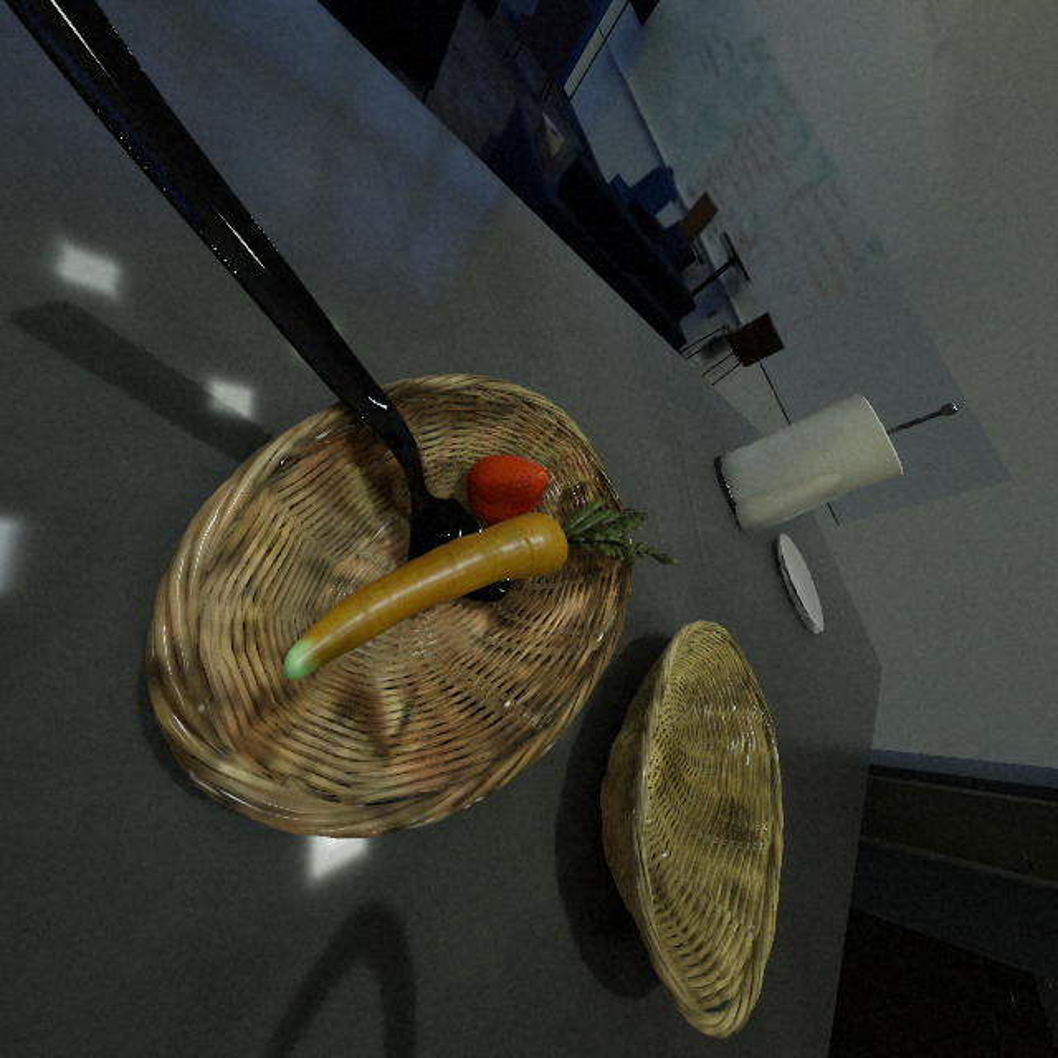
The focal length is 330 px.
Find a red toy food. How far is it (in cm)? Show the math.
Position in the image: (508, 478)
Edges: (466, 499), (545, 471)
Apparent span = √((545 - 466)² + (499 - 471)²) = 84 px
Real span ≈ 4.8 cm
Depth = focal length · real span / apparent span = 330 · 4.8 / 84 = 18.9 cm
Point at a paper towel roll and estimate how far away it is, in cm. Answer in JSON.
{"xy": [834, 433], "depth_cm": 51.8}
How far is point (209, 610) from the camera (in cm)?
8.4
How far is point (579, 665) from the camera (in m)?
0.170
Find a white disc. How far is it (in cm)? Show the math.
Position in the image: (802, 582)
Edges: (782, 534), (820, 629)
Apparent span = √((820 - 782)² + (629 - 534)²) = 102 px
Real span ≈ 22.2 cm
Depth = focal length · real span / apparent span = 330 · 22.2 / 102 = 71.8 cm
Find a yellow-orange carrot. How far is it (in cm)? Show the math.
Position in the image: (505, 549)
Edges: (309, 628), (647, 523)
Apparent span = √((647 - 309)² + (628 - 523)²) = 354 px
Real span ≈ 18.7 cm
Depth = focal length · real span / apparent span = 330 · 18.7 / 354 = 17.4 cm
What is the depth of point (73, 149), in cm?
14.2
